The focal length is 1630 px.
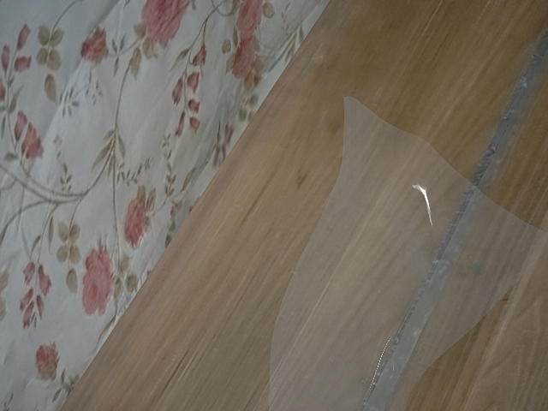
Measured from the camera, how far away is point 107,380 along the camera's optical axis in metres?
1.52

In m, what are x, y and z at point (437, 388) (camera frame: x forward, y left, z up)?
(1.467, -0.147, -0.165)

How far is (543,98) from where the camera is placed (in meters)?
1.70

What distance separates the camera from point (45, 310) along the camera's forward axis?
1436mm

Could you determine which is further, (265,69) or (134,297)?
(265,69)

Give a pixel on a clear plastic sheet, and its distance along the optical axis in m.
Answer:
(446, 247), 1.546 m

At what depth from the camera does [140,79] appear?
1.56m

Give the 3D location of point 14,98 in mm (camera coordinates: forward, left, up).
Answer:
(1356, 216, 89)

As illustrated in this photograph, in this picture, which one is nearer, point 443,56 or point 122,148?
point 122,148

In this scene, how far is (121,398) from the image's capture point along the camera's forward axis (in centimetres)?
150.1

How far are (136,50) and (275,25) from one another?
0.30 meters

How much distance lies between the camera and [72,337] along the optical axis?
1492 millimetres

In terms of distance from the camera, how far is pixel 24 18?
4.432ft

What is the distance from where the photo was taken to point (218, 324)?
154.7 cm

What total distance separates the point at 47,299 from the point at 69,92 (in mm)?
183

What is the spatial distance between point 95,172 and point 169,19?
181mm

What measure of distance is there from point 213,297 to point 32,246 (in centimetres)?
23.3

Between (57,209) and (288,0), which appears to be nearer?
(57,209)
